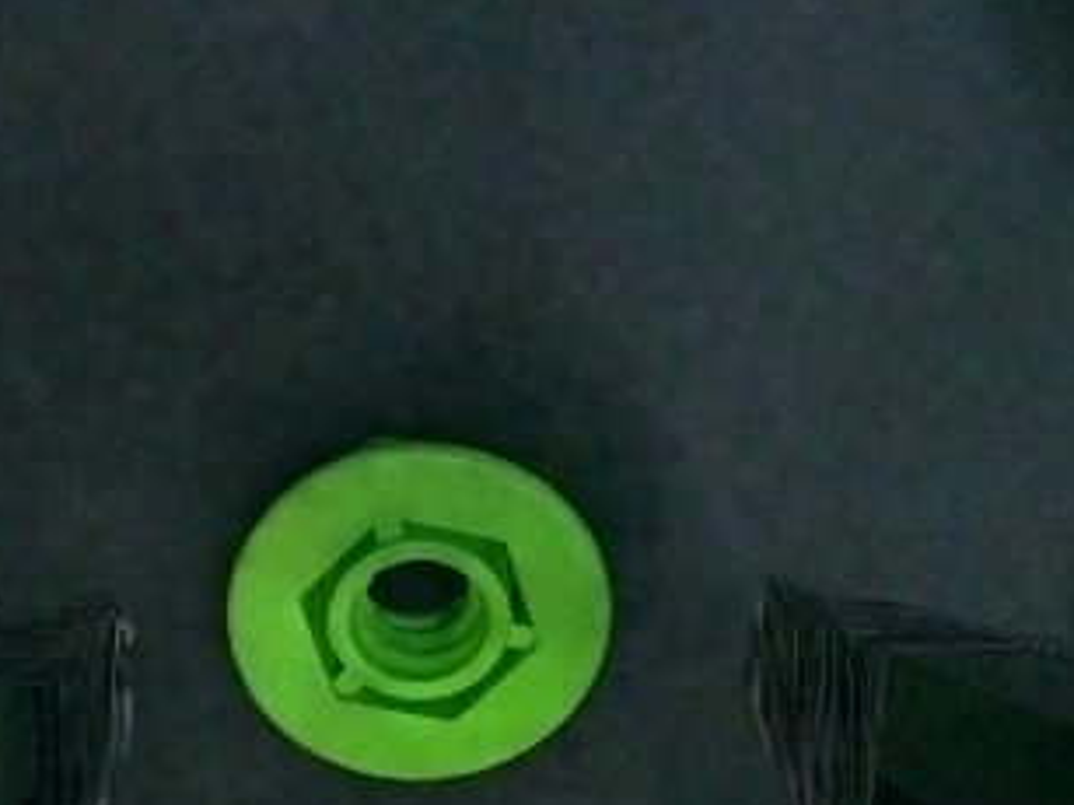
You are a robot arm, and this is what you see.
[INFO] the small green toy at <470, 694> distance to camera (centimeters): 15.5
[INFO] the small green toy at <470, 694> - width (centimeters): 3.4
